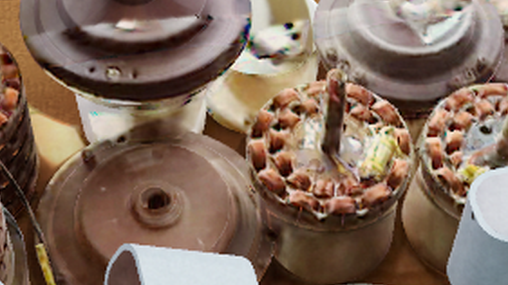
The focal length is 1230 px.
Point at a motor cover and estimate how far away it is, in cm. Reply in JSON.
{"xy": [179, 22], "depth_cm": 86.2}
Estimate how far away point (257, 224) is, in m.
0.92
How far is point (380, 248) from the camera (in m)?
0.93
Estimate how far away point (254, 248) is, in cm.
90.8
